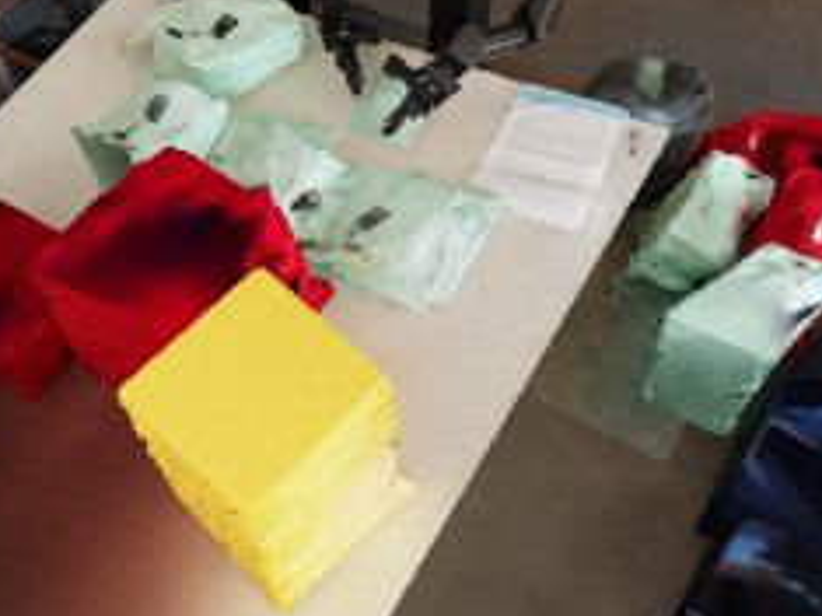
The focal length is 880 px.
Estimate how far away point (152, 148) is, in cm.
225.6
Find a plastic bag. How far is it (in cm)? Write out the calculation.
Pixel: (543, 134)
Edge pixels: (501, 126), (600, 172)
Apparent size = √((600 − 501)² + (172 − 126)²) = 109 px
True size ≈ 30.6 cm
Depth = focal length × true size / apparent size = 880 × 30.6 / 109 = 247.0 cm
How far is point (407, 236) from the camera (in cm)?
222.5
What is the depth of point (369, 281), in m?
2.208
